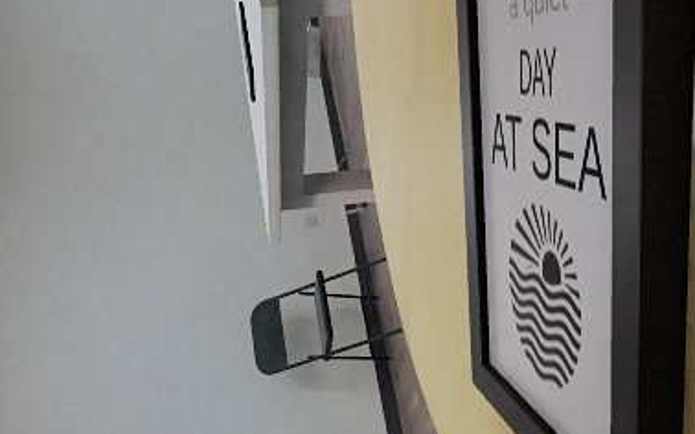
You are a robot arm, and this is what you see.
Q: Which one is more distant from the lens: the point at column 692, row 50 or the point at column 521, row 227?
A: the point at column 521, row 227
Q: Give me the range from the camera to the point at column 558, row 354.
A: 27 cm
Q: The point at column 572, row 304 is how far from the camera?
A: 26 cm
